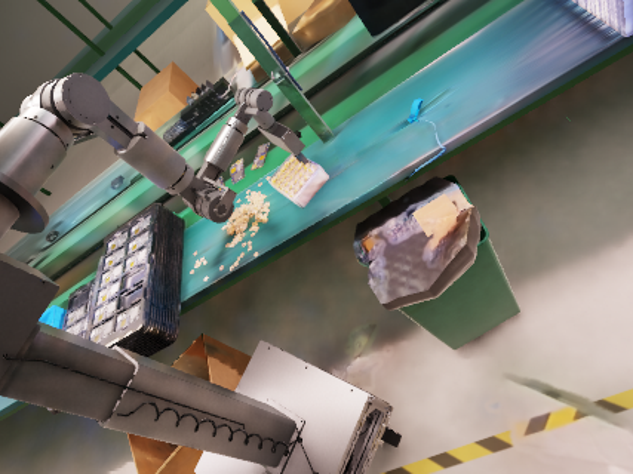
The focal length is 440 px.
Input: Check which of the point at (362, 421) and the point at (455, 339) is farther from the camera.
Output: point at (455, 339)
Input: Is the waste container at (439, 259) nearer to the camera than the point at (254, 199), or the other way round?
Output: waste container at (439, 259)
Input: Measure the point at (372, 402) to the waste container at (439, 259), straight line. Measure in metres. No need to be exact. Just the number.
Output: 0.5
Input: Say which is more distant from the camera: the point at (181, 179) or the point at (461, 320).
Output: point at (461, 320)
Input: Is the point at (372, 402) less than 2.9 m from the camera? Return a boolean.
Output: True
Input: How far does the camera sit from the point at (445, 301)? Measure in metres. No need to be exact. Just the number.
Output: 1.4
